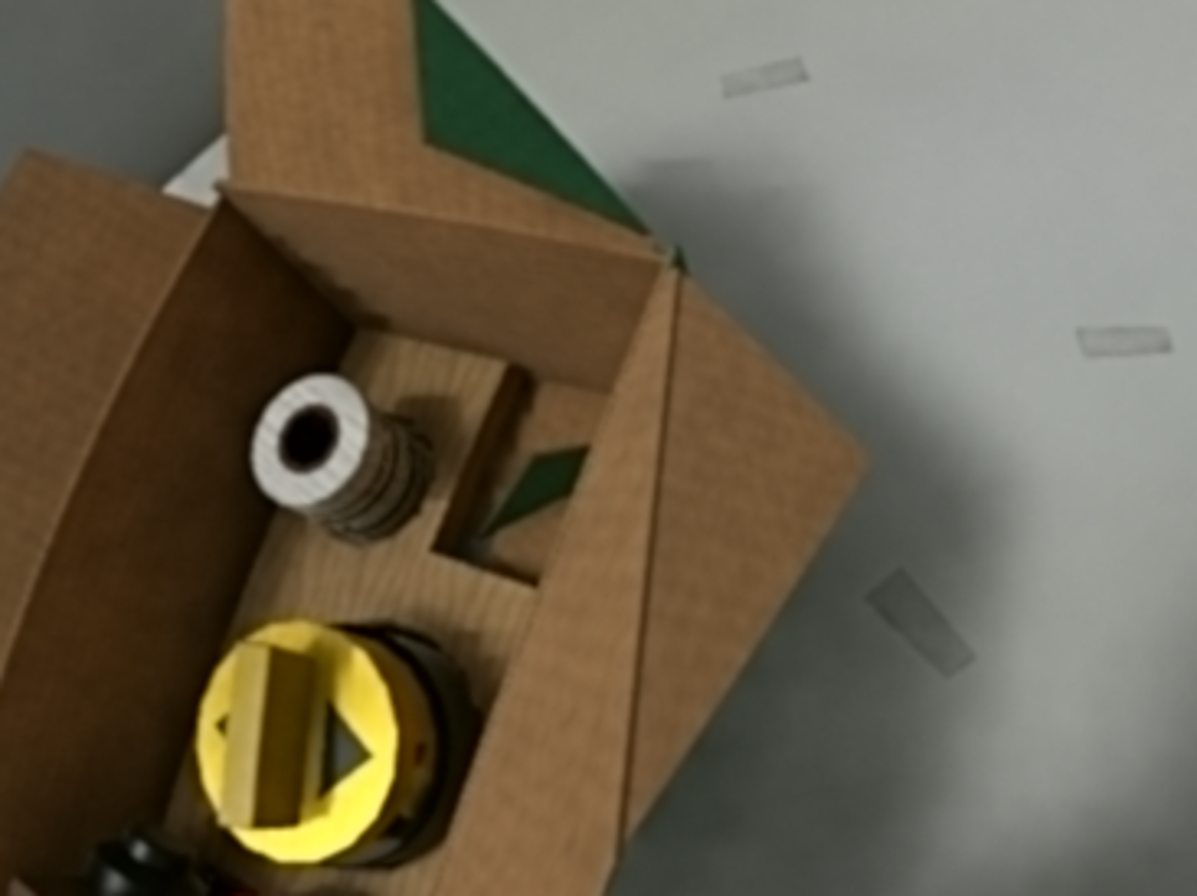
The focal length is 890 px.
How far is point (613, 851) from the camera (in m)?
0.098
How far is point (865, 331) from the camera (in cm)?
24.9
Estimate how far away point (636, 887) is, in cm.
21.7
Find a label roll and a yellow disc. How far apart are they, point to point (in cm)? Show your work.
Label roll: pixel (299, 452), depth ≈ 21.8 cm
Yellow disc: pixel (295, 730), depth ≈ 18.1 cm
Offset across the image ≈ 6.5 cm
Depth offset = 21.8 - 18.1 = 3.7 cm
Total distance = √(offset across the image² + depth offset²) = √(6.5² + 3.7²) = 7.5 cm
